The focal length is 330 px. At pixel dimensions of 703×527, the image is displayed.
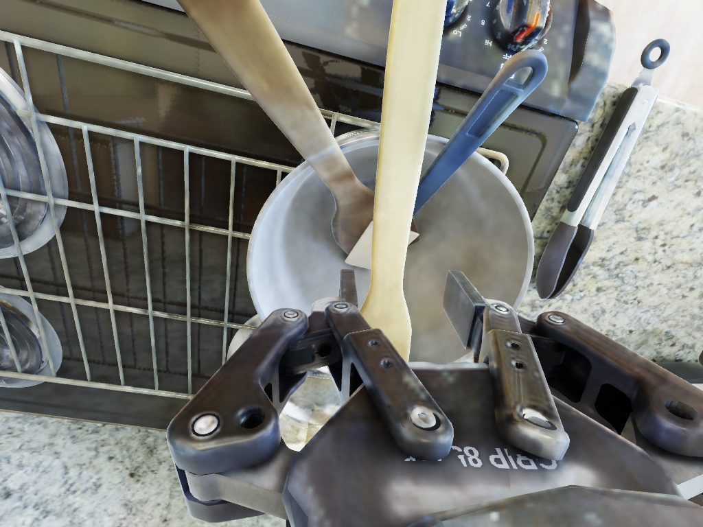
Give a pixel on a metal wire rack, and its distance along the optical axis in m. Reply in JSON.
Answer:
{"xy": [3, 192], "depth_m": 0.319}

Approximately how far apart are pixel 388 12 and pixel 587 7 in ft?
0.599

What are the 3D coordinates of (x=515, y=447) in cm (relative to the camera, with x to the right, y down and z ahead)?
(3.6, 4.1, 7.3)

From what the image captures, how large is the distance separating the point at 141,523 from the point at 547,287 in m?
0.587

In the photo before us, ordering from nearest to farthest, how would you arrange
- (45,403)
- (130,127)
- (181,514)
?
(130,127) → (181,514) → (45,403)

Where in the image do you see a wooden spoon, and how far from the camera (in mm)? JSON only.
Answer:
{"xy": [419, 55], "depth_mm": 160}

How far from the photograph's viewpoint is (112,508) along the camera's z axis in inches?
16.97

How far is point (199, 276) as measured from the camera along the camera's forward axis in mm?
389

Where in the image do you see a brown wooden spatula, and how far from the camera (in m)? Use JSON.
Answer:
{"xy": [234, 37], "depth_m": 0.109}

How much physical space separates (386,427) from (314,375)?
11.15 inches

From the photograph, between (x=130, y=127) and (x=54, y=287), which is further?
(x=54, y=287)

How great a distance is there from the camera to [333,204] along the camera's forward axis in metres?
0.327

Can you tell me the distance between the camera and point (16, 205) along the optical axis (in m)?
0.335

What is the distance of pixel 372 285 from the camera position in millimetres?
229

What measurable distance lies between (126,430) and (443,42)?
0.673 m

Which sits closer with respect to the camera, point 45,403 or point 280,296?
point 280,296

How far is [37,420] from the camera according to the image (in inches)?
19.76

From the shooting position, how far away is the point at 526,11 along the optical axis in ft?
0.881

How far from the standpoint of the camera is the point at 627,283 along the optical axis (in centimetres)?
42.3

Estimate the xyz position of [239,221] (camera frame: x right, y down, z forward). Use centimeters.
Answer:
(-12.1, -4.5, 35.9)
